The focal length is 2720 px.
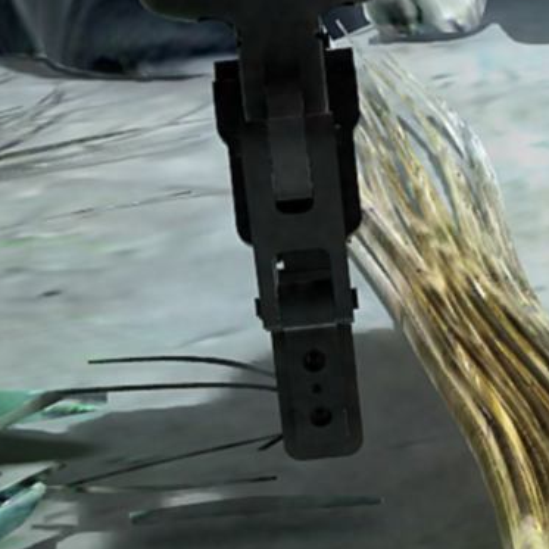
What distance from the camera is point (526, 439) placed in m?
0.790

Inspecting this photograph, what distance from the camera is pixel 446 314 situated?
0.915m

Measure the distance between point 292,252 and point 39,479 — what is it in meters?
0.098

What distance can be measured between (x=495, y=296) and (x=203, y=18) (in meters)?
0.226

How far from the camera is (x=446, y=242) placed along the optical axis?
99.8cm

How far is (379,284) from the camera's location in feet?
3.256

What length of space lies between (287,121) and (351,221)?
51mm

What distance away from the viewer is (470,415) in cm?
83.2

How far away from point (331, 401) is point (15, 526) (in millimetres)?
96

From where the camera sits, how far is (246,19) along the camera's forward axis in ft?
2.329

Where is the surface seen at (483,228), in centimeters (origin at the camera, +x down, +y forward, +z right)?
(-1.7, 101.8, 7.8)

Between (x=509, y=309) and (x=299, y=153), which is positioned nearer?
(x=299, y=153)

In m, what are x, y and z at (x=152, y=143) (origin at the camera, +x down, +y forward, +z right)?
(-0.060, 1.259, -0.056)

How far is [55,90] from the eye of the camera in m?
1.381

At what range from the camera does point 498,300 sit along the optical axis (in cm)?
91.0

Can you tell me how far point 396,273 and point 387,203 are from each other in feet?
0.308

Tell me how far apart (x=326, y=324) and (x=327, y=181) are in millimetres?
44

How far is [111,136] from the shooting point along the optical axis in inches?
50.02

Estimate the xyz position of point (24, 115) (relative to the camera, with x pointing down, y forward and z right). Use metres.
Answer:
(-0.077, 1.334, -0.122)
